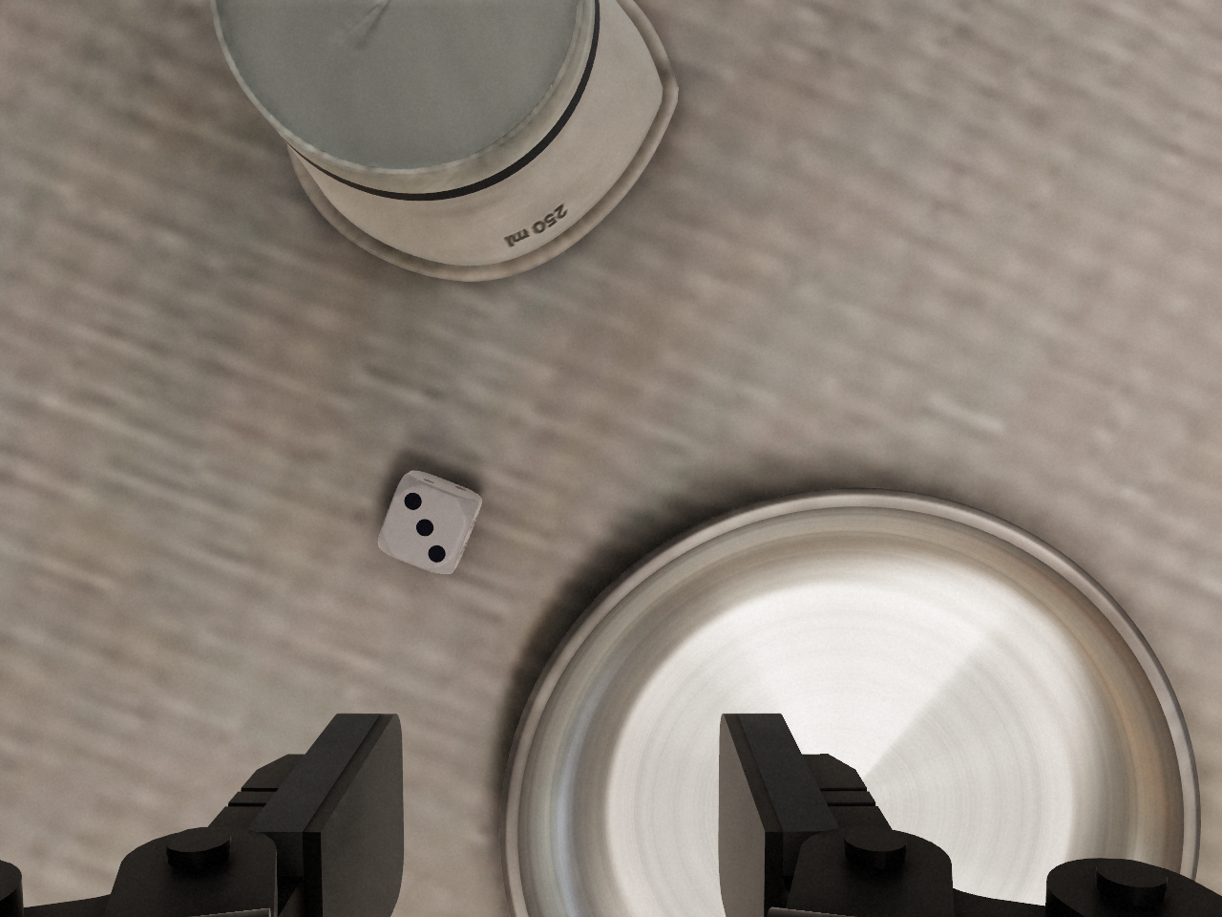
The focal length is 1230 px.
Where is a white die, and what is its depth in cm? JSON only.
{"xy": [421, 522], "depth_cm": 23.9}
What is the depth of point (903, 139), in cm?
24.8
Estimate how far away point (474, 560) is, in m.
0.255
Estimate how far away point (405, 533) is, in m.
0.239
